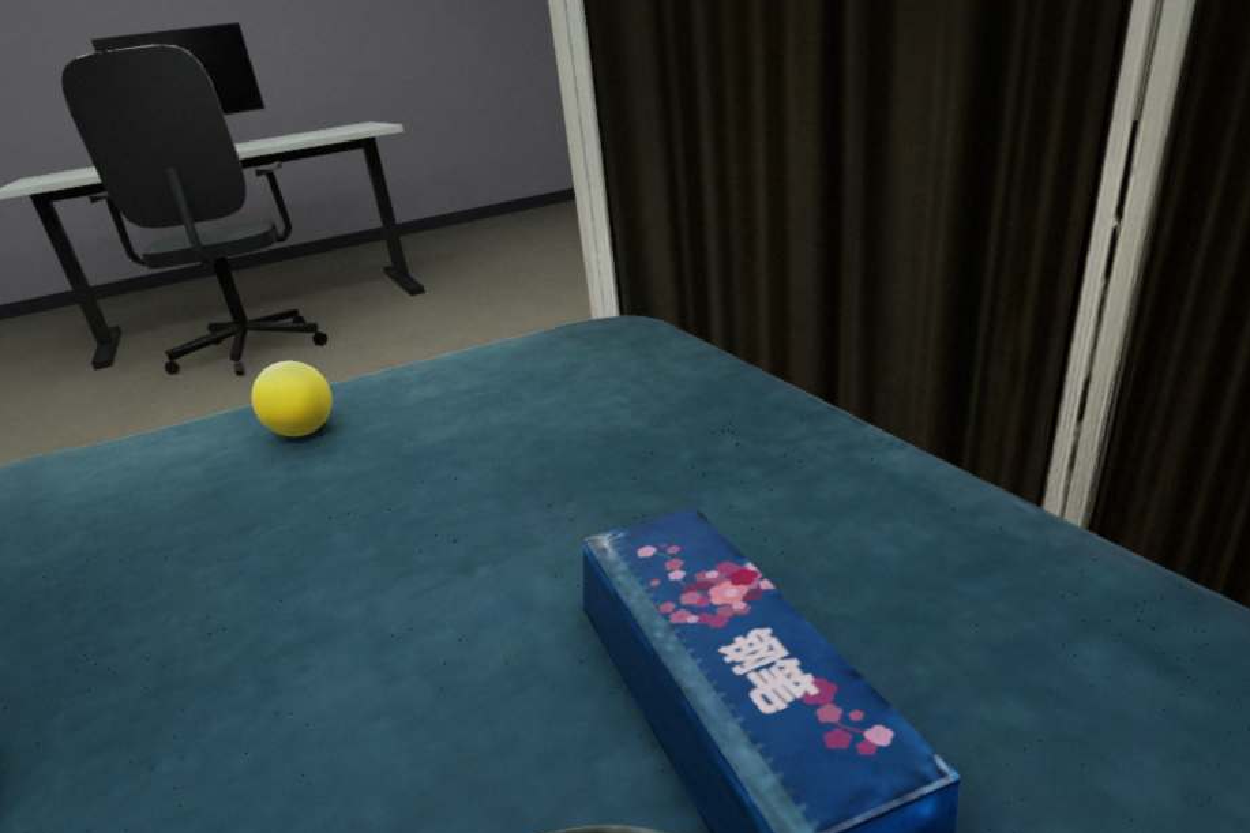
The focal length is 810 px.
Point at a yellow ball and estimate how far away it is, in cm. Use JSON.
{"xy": [291, 396], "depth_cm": 52.2}
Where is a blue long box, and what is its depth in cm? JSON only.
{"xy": [769, 701], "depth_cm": 23.2}
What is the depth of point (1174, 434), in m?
0.820
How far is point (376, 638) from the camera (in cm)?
34.2
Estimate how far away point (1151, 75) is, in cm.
73.7
